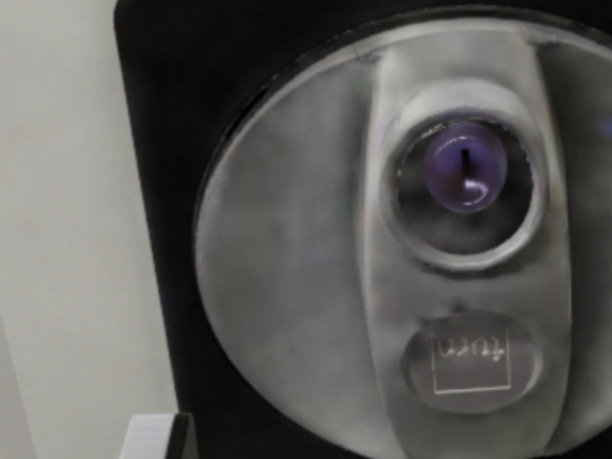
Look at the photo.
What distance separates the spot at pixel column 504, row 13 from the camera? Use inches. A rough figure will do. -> About 7 inches
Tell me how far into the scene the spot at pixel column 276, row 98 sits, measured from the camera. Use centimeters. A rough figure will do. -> About 17 centimeters
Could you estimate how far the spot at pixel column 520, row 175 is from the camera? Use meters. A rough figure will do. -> About 0.16 meters
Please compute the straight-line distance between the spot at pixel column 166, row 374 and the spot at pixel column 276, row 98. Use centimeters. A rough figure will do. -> About 5 centimeters
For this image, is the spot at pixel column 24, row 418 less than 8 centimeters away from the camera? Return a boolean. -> False
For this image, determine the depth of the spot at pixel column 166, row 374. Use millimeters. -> About 201 millimeters
